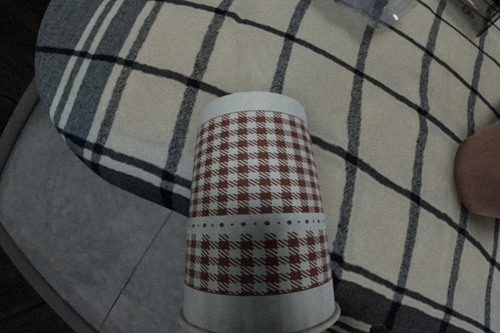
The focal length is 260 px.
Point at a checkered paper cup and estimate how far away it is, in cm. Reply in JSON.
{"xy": [243, 188], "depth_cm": 9.1}
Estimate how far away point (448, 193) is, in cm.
14.5
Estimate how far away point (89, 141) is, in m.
0.153
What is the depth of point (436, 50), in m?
0.156
